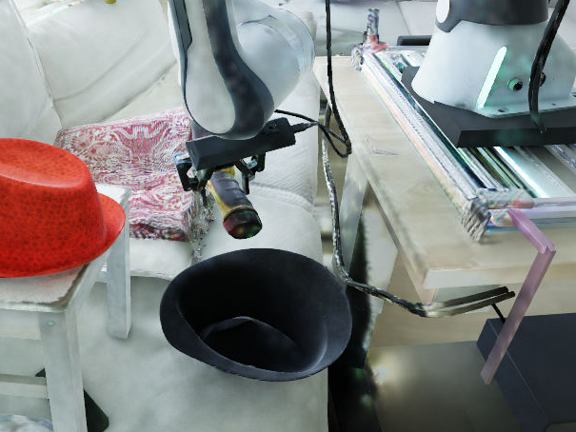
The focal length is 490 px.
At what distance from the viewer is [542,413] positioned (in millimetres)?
914

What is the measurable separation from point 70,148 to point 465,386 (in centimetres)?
98.6

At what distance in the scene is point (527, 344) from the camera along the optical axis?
103.0 cm

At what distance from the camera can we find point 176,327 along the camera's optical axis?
0.663m

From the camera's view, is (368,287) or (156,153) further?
(156,153)

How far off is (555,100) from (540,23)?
0.112 meters

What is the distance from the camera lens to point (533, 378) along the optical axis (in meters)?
0.968

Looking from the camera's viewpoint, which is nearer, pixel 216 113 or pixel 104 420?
pixel 216 113

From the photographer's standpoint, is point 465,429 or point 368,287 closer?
point 368,287

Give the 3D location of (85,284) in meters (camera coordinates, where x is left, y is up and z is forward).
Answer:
(0.242, -0.082, 0.569)

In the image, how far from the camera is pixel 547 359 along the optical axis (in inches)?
39.56

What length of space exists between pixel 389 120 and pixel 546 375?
0.622 m

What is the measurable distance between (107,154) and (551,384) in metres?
1.007

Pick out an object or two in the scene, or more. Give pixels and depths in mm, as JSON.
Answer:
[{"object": "black hat", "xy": [240, 298], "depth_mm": 785}, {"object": "red hat", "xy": [6, 222], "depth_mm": 505}]

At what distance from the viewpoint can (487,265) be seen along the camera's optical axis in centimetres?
48.3

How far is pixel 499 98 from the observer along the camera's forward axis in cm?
62.3

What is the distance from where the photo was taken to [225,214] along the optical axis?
72.5 cm

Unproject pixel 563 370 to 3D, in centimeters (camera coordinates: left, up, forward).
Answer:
(-53.5, -30.1, 98.6)
